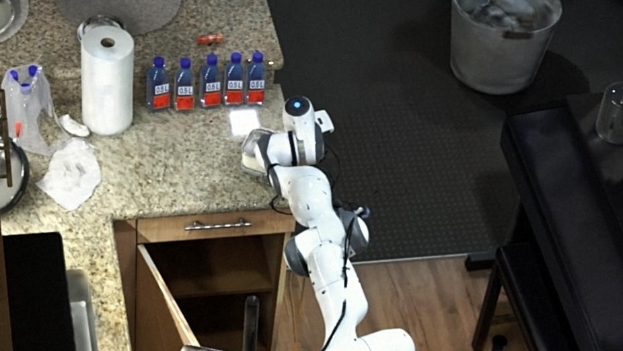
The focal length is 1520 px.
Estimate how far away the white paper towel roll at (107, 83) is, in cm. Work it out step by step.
Physical size ≈ 31.9 cm
Edges: (107, 25), (107, 135)
Size in pixels = 135 - 25 = 110 px
Depth = focal length × physical size / size in pixels = 1520 × 31.9 / 110 = 440.8 cm
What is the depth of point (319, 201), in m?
3.77
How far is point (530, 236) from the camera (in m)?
5.36
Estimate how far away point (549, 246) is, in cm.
459.7
